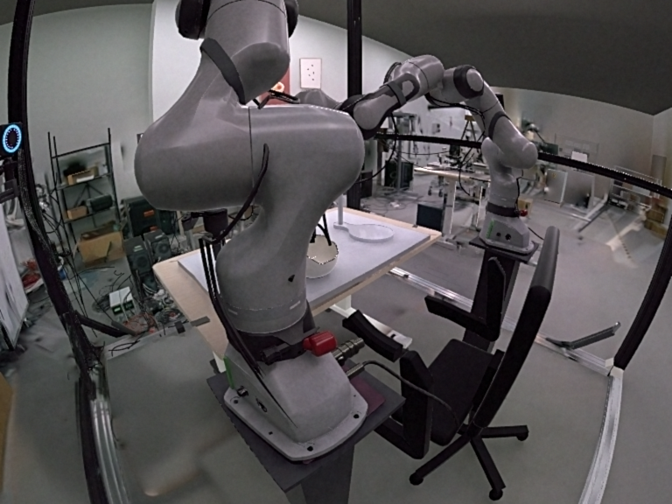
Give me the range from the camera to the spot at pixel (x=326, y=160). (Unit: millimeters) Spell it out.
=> two hundred seventy-one millimetres
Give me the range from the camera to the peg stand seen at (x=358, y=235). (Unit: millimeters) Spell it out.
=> one thousand forty millimetres
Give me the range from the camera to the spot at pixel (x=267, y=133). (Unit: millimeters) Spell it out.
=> two hundred forty-six millimetres
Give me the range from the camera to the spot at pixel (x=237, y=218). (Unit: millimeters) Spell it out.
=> two hundred fifty-one millimetres
